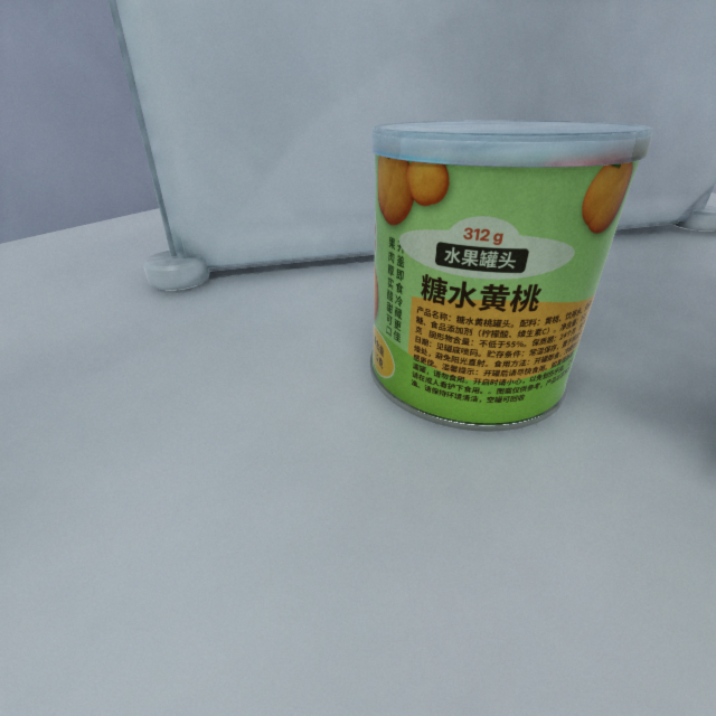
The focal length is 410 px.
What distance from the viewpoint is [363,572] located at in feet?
0.308

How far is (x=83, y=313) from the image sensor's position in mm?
211

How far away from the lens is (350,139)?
0.749ft

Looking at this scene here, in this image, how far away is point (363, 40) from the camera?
20.6cm

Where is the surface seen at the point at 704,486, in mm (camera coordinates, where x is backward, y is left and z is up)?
(-114, -97, -36)

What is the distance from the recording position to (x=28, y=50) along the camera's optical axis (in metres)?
0.345

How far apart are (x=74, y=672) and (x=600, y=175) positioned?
0.152m

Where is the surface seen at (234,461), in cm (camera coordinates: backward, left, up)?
(-12.3, 3.7, -3.1)

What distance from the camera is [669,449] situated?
12.6cm

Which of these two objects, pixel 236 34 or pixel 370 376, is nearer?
pixel 370 376

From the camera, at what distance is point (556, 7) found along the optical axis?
0.223 m

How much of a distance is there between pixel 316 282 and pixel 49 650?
19.6 cm

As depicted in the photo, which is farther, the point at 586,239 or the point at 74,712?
the point at 586,239

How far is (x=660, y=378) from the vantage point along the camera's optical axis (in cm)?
15.7

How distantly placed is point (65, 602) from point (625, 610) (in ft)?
0.397

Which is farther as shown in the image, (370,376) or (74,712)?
(370,376)

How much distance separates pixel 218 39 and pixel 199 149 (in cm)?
4.9
